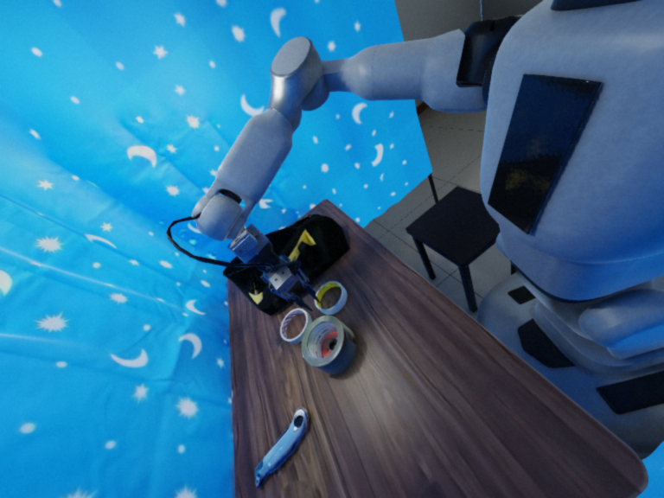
Seen from the camera, of the stool at (460, 209) and the clear packing tape roll at (316, 360) the further one is the stool.
Seen from the camera, of pixel (420, 481) and the white tape roll at (340, 306) the further one is the white tape roll at (340, 306).
Seen from the camera, of the utility knife at (265, 468) and pixel (457, 246) the further one is pixel (457, 246).
